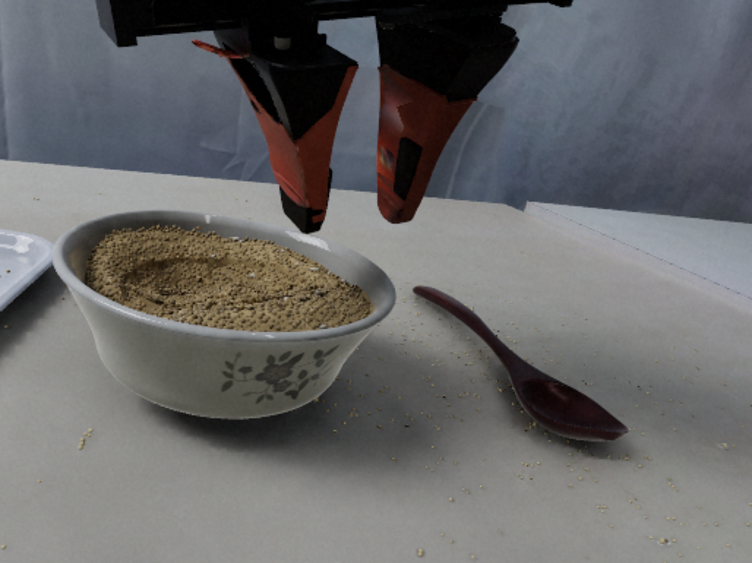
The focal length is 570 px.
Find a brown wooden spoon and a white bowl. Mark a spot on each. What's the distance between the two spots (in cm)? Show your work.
Brown wooden spoon: at (549, 407), depth ≈ 27.0 cm
White bowl: at (183, 366), depth ≈ 17.7 cm
Difference across the image ≈ 15.3 cm
Depth difference = 27.0 - 17.7 = 9.3 cm
Total distance = √(difference across the image² + depth difference²) = √(15.3² + 9.3²) = 17.9 cm
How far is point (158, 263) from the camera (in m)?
0.245
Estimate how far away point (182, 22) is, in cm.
15.6
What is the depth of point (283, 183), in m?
0.213
